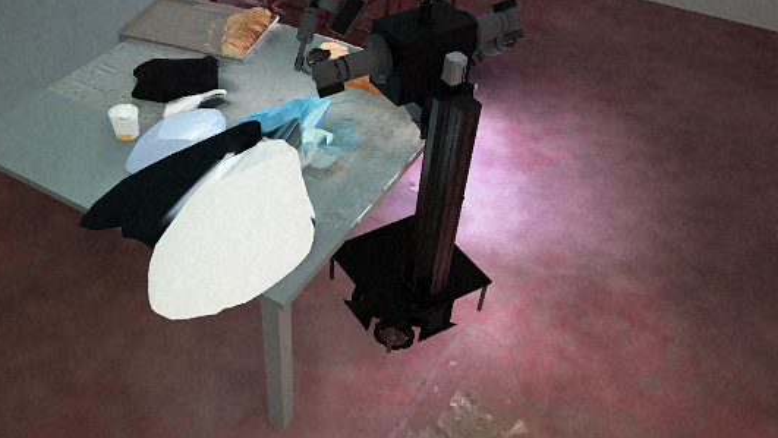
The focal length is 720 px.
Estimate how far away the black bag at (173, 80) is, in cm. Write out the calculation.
Actual span ≈ 33.4 cm
Opposite edges: (136, 82), (218, 78)
Span in pixels = √((218 - 136)² + (82 - 78)²) = 82 px
Distance = focal length · actual span / span in pixels = 720 · 33.4 / 82 = 293.3 cm
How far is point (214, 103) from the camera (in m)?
2.89
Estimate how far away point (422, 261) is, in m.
2.80
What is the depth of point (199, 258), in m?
2.15
